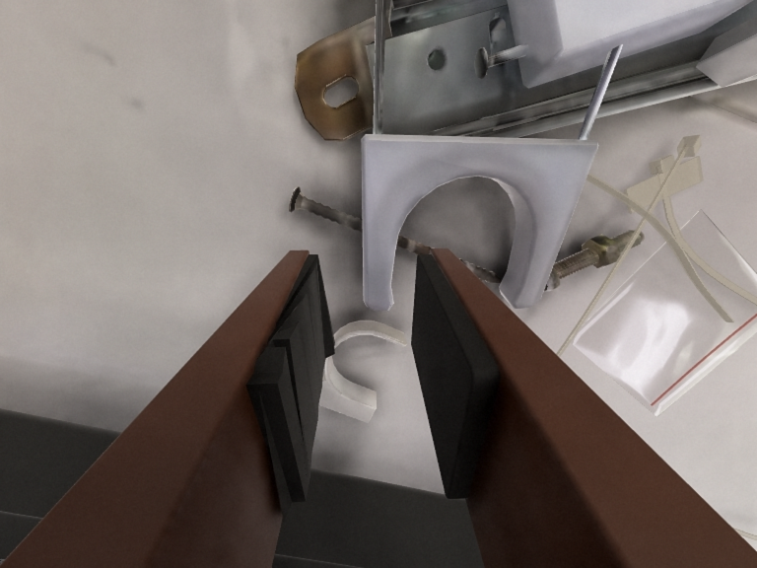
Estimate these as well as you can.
distance from camera to the cream zip tie at (625, 249) = 0.085m.
the point at (737, 15) forward separation from the fingertips along the gripper's axis = 0.031m.
the cream zip tie at (625, 249) horizontal side vs hand = Right.
tool tip to the point at (618, 51) along axis = 0.016m.
gripper line to the cream zip tie at (625, 249), vertical (wrist cam) = Up 0.005m.
gripper aim correction toward the point at (248, 62) = Left 0.034m; up 0.055m.
the point at (737, 15) side-to-side offset relative to the gripper = Right 0.092m.
the point at (618, 51) L-R distance from jaws = Right 0.054m.
